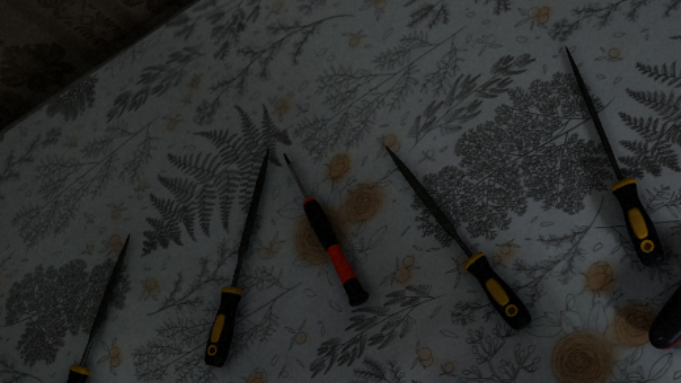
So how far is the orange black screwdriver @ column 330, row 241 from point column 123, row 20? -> around 13 in
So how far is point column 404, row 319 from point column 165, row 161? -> around 11 in
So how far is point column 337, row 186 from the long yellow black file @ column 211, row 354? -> around 6 in
